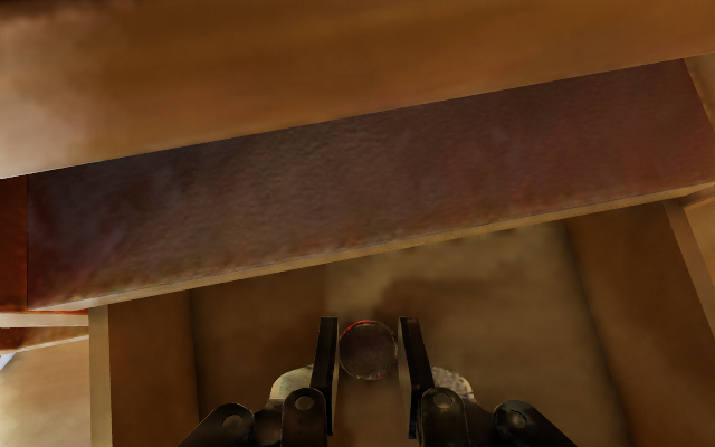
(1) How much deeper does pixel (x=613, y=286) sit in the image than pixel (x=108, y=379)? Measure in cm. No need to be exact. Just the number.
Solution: 4
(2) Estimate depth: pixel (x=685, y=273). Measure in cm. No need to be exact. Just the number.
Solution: 13
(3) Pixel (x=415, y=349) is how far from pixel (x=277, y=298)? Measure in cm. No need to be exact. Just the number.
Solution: 8
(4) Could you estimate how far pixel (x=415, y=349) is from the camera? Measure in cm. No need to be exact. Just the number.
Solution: 13
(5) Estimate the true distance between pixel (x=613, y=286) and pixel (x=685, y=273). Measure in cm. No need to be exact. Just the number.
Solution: 4
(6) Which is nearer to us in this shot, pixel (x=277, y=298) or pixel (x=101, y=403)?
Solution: pixel (x=101, y=403)
